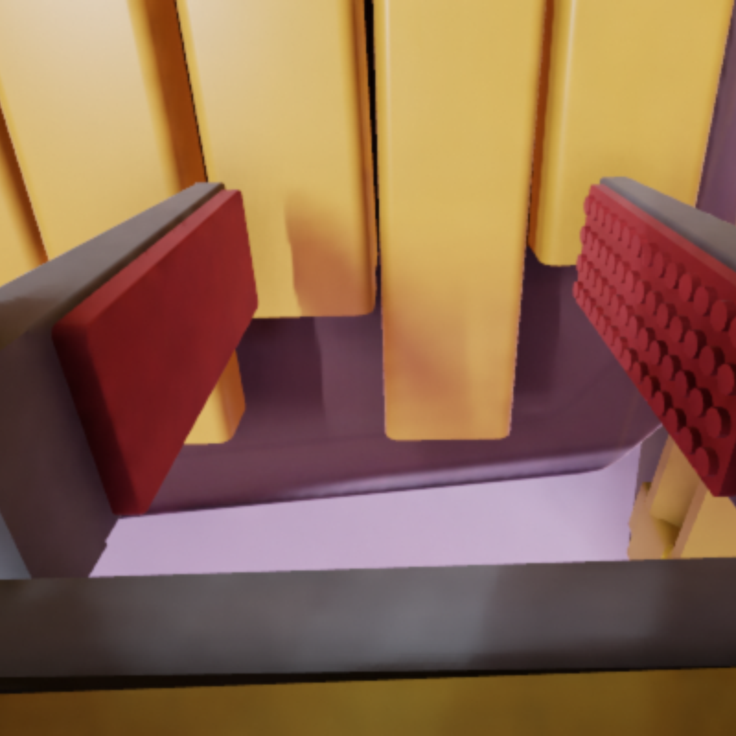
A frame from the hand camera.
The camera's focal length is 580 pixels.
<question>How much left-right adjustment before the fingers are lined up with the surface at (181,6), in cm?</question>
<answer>Left 4.1 centimetres</answer>
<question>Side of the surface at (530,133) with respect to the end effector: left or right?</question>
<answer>Right</answer>
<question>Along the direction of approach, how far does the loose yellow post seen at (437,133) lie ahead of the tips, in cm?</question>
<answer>1.9 centimetres</answer>
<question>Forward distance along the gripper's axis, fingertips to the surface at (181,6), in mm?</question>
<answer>20 millimetres</answer>
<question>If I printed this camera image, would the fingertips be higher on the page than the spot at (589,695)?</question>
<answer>Yep</answer>
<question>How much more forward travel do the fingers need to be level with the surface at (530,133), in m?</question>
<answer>0.020 metres</answer>
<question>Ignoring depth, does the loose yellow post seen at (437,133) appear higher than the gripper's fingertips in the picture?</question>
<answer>Yep</answer>
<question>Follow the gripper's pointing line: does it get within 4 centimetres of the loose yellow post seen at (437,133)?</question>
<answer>Yep</answer>
